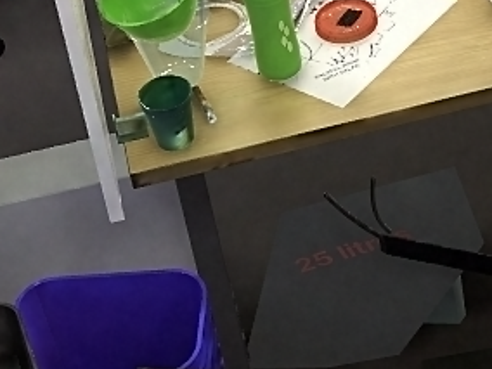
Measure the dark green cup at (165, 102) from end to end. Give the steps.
Real size ~ 10.4 cm
Edges: (164, 76), (168, 150)
Size in the image = sqrt((168 - 164)**2 + (150 - 76)**2) = 74 px
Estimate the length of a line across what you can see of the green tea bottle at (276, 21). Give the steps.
Real size ~ 6.0 cm
Edges: (251, 27), (292, 18)
Size in the image = sqrt((292 - 251)**2 + (27 - 18)**2) = 42 px
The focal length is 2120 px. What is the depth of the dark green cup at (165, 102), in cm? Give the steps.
Depth = focal length * real size / size in the image = 2120 * 10.4 / 74 = 297.9 cm
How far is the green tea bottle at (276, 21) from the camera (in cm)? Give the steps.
Depth = focal length * real size / size in the image = 2120 * 6.0 / 42 = 302.9 cm
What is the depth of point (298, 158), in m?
4.049
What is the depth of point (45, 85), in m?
4.385
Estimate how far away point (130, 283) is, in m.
3.054
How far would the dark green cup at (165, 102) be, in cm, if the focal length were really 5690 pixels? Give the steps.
Depth = focal length * real size / size in the image = 5690 * 10.4 / 74 = 799.7 cm
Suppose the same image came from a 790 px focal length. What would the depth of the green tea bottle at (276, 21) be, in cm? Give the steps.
Depth = focal length * real size / size in the image = 790 * 6.0 / 42 = 112.9 cm
